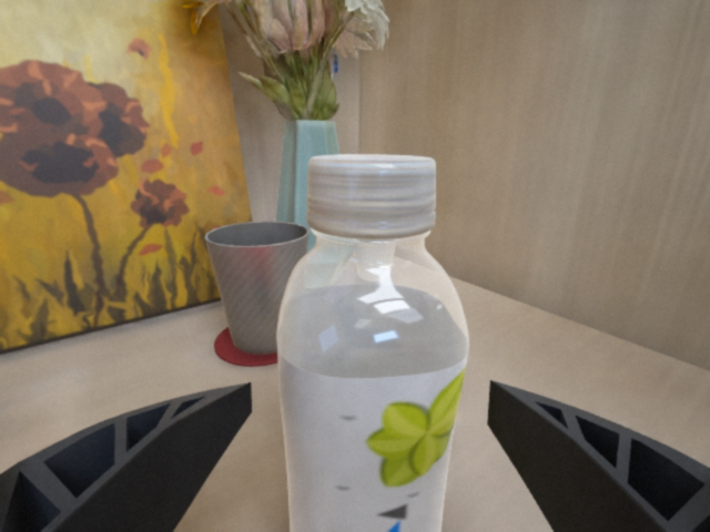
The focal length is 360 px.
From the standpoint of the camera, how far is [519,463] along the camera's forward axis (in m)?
0.099

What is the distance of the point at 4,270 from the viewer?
0.315 meters

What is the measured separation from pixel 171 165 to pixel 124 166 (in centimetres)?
4.3

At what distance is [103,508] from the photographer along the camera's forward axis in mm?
64

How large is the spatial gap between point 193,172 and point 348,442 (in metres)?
0.374

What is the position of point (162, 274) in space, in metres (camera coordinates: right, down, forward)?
(-0.208, 0.009, 0.388)

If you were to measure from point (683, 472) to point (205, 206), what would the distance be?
0.424 metres

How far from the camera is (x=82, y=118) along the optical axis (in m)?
0.337

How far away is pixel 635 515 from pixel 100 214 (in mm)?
425

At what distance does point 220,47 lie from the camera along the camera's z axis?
0.401 m

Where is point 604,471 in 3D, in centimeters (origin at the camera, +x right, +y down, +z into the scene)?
(4.7, 3.9, 6.8)

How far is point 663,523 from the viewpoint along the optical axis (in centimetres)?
5.7

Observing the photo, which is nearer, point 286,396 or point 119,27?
point 286,396

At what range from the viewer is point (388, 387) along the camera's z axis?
3.92 inches

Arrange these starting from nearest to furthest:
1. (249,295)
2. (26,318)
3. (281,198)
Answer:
(249,295)
(26,318)
(281,198)

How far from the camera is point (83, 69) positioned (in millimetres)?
334

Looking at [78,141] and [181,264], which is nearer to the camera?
[78,141]
